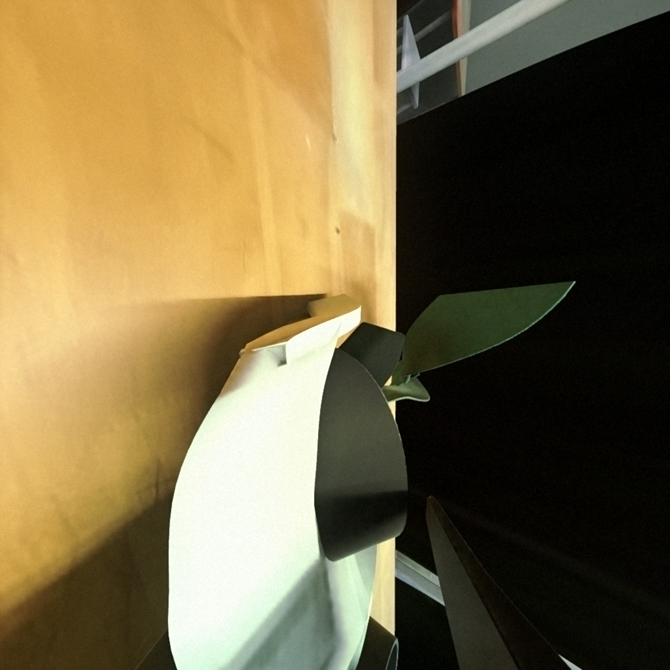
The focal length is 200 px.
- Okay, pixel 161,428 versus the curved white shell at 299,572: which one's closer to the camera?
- the curved white shell at 299,572
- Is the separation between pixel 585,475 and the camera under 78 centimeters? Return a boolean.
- true
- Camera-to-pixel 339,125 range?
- about 16.0 centimeters
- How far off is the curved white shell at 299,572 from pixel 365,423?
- about 4.7 centimeters
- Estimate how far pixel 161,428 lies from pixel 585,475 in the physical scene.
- about 73.8 centimeters
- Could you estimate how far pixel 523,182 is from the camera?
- about 38.2 centimeters
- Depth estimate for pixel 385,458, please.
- about 8.8 centimeters
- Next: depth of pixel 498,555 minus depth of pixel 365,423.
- about 47.6 centimeters
